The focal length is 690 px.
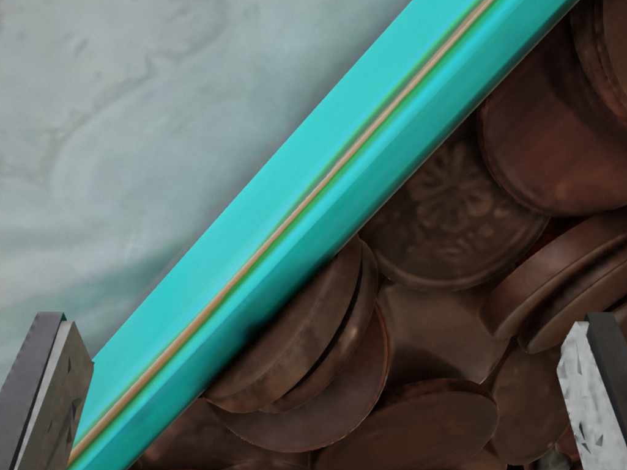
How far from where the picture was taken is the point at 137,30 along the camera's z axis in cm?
25.9

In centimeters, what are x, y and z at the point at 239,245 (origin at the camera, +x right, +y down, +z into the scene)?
(-2.8, 0.4, 25.8)

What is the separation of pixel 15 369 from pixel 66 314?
209 mm

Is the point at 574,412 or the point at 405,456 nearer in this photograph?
the point at 574,412

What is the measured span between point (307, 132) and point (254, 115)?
0.027 metres

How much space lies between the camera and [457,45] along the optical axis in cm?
18.7

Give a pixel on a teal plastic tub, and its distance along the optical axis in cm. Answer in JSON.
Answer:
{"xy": [459, 55], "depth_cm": 18.5}

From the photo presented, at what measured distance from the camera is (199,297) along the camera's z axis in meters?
0.259

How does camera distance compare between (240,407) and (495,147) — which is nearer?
(240,407)

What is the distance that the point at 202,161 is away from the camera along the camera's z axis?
0.289 metres

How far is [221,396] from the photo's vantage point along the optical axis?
21.0 cm

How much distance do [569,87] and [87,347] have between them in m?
0.234

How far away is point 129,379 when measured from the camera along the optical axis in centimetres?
26.5

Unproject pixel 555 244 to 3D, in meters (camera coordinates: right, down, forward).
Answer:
(0.085, 0.003, 0.240)

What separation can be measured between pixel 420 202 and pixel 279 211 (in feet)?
0.164

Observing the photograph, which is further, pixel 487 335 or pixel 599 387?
pixel 487 335

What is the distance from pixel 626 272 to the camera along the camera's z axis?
0.869ft

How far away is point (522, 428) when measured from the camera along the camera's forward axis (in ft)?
1.070

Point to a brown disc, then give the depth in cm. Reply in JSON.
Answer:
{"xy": [614, 265], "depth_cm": 24.9}
